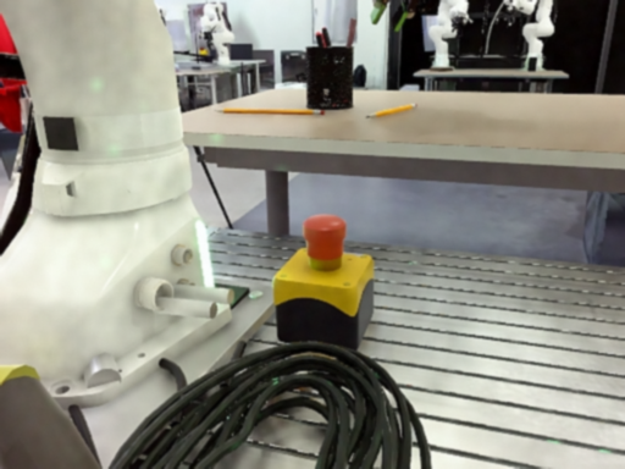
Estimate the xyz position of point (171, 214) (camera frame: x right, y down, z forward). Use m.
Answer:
(-0.113, -0.016, 0.433)

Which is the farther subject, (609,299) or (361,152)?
(361,152)

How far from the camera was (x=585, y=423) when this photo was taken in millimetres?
373

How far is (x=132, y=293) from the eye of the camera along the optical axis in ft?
1.30

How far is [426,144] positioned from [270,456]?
1.348ft

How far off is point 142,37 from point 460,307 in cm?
37.2

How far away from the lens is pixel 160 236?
1.371ft

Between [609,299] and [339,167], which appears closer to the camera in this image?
[609,299]

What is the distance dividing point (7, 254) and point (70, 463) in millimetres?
181

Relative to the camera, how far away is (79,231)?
15.32 inches

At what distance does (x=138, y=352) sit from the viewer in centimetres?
39.8

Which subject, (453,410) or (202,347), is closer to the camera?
(453,410)

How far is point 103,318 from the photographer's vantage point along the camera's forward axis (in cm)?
37.3

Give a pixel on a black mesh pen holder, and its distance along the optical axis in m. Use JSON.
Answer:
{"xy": [313, 76], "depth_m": 0.904}

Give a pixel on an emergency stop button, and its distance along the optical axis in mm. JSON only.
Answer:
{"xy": [343, 290], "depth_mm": 437}

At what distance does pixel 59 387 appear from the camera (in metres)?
0.36

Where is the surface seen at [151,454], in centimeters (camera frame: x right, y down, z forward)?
(-9.2, 12.7, 31.1)

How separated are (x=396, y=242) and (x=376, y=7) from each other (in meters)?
2.01

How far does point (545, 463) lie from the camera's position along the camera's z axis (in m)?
0.34
